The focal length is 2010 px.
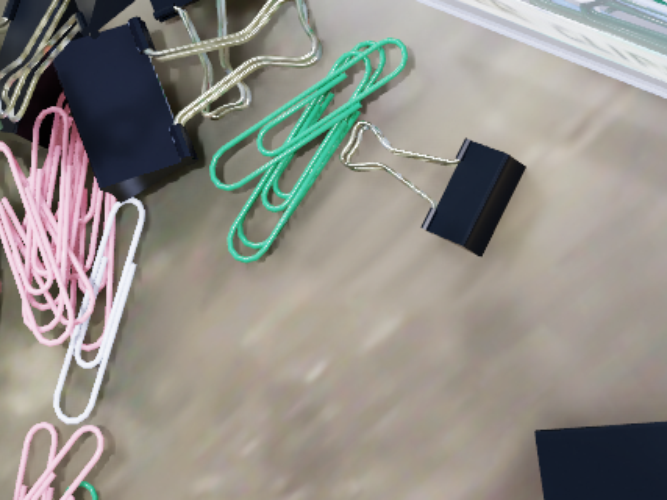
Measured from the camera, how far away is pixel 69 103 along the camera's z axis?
0.405 meters

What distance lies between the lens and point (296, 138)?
1.301ft

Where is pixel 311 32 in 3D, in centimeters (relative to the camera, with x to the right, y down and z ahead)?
(-0.4, -4.3, 40.0)

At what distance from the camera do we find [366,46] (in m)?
0.399

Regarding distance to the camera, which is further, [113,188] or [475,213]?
[113,188]

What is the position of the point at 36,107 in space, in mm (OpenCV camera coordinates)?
(-62, -30, 421)

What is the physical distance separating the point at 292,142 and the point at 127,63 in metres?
0.039

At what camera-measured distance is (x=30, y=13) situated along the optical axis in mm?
428

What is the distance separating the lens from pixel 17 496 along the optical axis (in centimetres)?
41.0

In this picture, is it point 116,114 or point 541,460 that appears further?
point 116,114

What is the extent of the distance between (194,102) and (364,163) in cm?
3.9

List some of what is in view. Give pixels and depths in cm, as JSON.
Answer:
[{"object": "white paper clip", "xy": [114, 324], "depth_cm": 40.7}, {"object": "pink paper clip", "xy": [32, 432], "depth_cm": 41.2}, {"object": "binder clip", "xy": [89, 13], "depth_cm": 32.7}]

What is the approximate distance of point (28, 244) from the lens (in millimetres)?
414

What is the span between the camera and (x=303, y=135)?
39.6cm

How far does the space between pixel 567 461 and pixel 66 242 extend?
119 millimetres

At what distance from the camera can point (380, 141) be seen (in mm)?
389

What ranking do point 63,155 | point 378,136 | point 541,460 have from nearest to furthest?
point 541,460, point 378,136, point 63,155
